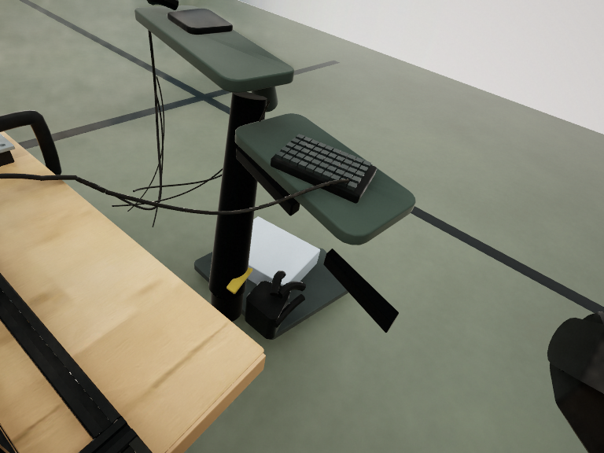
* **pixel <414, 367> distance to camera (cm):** 117.3
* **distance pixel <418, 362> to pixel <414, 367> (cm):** 2.8
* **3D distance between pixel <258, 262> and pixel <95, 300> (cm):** 90.0
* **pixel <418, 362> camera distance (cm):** 119.1
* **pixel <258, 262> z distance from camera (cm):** 123.6
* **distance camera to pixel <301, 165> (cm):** 64.0
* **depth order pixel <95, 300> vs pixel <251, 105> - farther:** pixel <251, 105>
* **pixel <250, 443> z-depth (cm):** 93.7
